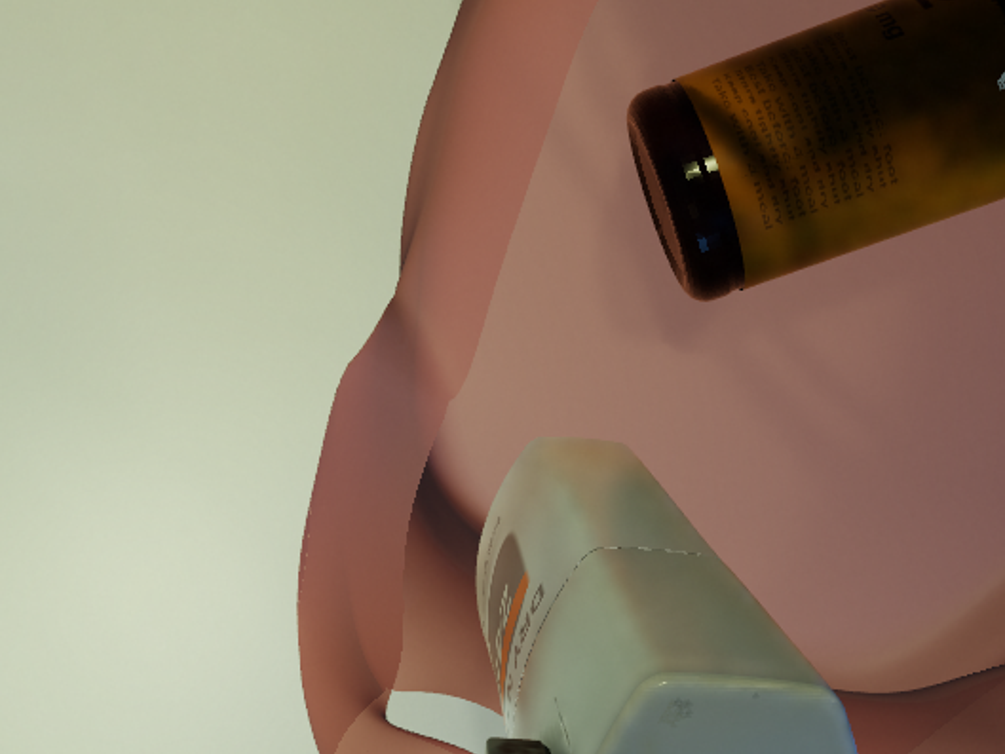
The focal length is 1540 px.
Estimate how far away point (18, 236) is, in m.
0.38
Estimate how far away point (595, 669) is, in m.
0.15
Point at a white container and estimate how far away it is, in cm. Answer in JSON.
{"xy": [597, 500], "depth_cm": 20.6}
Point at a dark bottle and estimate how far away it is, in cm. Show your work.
Position in the image: (846, 97)
Edge pixels: (840, 17), (917, 229)
Apparent size = sqrt((917 - 840)^2 + (229 - 17)^2) = 226 px
Real size: about 4.8 cm
Distance = focal length * real size / apparent size = 1540 * 4.8 / 226 = 32.7 cm
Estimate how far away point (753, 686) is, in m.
0.14
